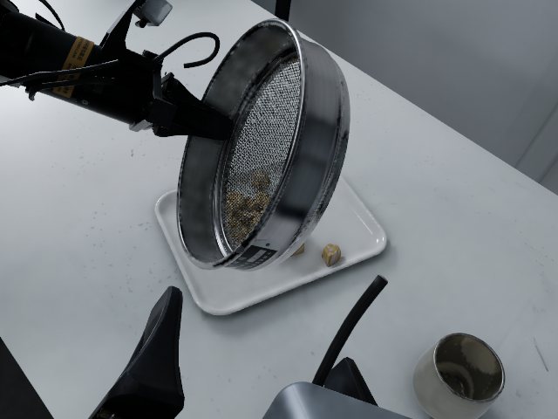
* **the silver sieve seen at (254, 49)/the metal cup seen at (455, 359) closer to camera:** The silver sieve.
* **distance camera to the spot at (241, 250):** 13.2 inches.
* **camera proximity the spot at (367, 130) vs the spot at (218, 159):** The spot at (218, 159).
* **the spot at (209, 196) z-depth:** 19.2 inches.
